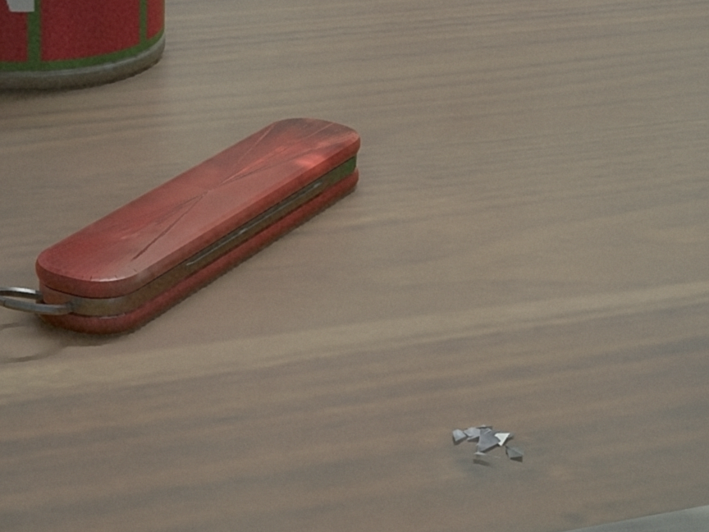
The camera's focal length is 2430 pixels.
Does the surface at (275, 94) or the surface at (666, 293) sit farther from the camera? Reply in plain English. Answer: the surface at (275, 94)
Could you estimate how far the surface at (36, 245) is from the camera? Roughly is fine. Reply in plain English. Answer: That's 0.44 meters.
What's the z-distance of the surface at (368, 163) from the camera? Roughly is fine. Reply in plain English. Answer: I'd estimate 0.48 meters.
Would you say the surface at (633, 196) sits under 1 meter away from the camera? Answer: Yep
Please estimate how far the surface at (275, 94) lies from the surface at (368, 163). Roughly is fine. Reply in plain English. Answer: It's about 0.04 meters.
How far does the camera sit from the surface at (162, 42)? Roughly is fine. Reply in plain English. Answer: About 0.54 meters from the camera.
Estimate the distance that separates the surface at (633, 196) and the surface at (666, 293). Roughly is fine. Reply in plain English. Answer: Best guess: 0.05 meters.
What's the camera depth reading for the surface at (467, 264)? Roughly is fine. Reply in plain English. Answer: Close to 0.44 meters.
